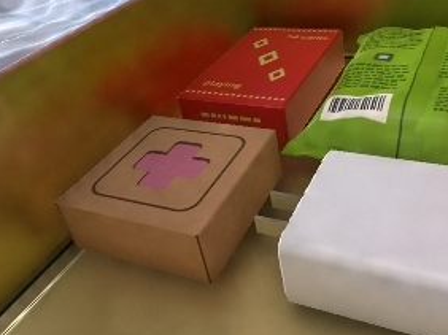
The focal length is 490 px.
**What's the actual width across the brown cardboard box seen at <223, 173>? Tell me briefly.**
Just about 2.5 in.

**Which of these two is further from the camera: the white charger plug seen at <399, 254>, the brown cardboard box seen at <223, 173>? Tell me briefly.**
The farther one is the brown cardboard box.

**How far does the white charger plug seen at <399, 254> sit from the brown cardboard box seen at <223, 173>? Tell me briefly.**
2.7 in or so.

